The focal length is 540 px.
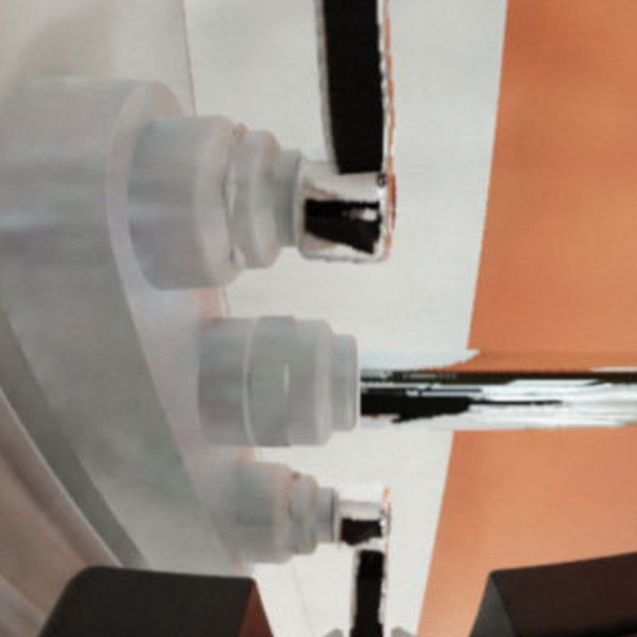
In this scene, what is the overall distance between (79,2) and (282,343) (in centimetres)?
8.8

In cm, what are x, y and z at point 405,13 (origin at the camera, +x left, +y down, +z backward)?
(-2.4, -9.4, -14.9)

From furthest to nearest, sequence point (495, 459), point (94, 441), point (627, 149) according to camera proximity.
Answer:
1. point (495, 459)
2. point (627, 149)
3. point (94, 441)

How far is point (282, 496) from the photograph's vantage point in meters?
0.15

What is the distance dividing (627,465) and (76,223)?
34.3cm

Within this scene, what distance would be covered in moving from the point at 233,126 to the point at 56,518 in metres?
0.08

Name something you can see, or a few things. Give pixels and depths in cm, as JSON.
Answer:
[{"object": "faucet handle", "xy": [357, 505], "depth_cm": 14.7}]

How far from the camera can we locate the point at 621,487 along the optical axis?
1.036 feet

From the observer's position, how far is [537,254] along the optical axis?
0.21 meters

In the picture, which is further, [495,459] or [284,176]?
[495,459]

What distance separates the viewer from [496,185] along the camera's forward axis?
0.20 m

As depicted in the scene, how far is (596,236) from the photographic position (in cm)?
20.6

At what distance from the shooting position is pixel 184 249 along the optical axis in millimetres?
85

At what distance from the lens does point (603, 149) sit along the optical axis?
182 millimetres

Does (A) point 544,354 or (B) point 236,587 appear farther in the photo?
(A) point 544,354

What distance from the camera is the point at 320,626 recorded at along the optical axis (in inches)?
18.14

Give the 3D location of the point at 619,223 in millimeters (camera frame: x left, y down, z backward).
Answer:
(-125, -41, -200)

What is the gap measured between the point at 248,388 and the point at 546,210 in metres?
0.15
